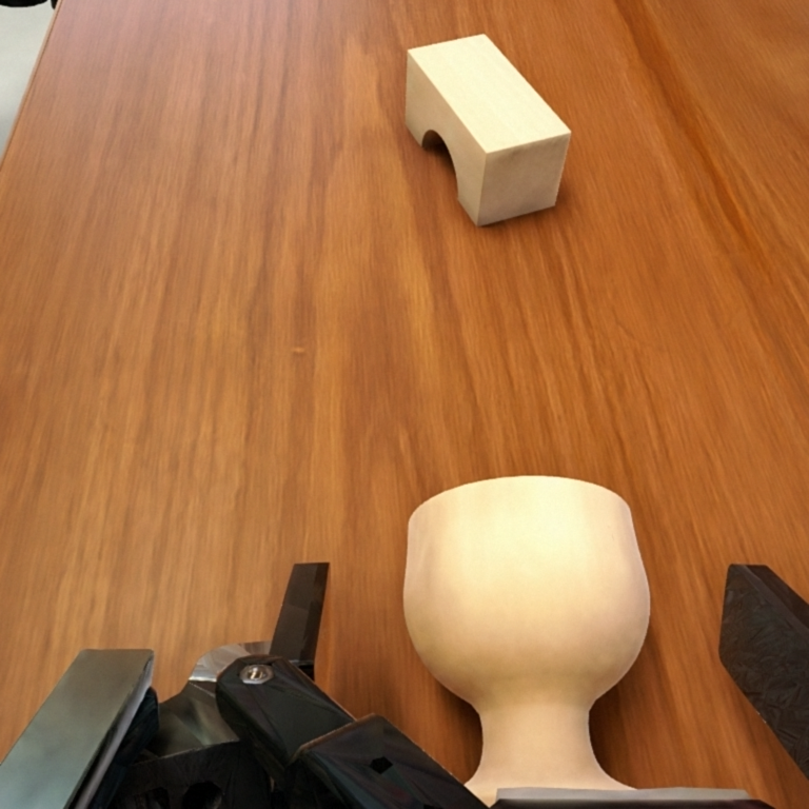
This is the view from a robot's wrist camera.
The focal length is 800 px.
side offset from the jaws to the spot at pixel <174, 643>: left: 8 cm
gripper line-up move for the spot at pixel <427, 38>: left: 1 cm / up: 15 cm
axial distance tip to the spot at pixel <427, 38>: 20 cm
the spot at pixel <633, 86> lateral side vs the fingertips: right
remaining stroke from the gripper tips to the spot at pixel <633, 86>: 18 cm
